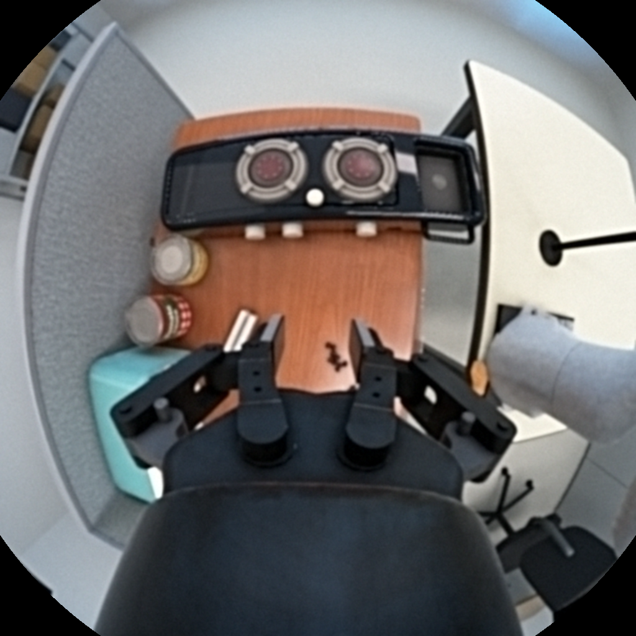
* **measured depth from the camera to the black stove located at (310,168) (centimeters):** 29.2
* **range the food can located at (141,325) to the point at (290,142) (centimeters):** 30.9
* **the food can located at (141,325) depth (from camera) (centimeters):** 30.0
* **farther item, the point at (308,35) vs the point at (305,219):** point at (308,35)
